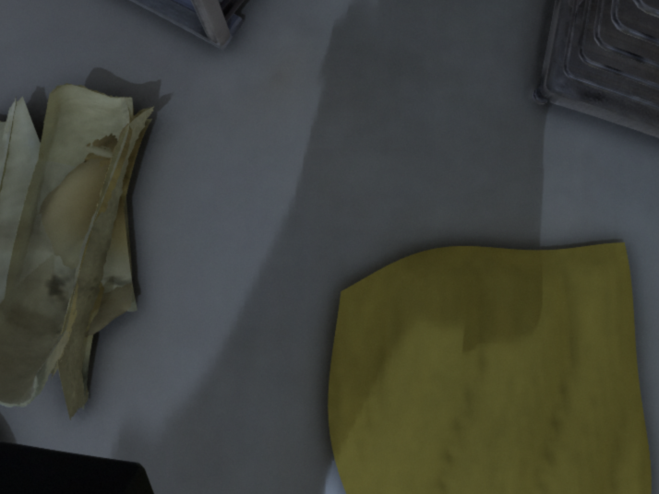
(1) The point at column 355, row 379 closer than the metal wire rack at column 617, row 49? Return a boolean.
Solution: false
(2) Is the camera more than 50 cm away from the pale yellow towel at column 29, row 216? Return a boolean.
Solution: false
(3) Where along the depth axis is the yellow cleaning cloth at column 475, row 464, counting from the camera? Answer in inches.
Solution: 9.4 in
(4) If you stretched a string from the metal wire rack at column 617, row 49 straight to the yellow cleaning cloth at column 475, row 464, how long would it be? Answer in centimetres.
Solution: 17.6 cm
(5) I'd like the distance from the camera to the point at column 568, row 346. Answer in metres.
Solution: 0.249 m
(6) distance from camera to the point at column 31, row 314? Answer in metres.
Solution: 0.257 m
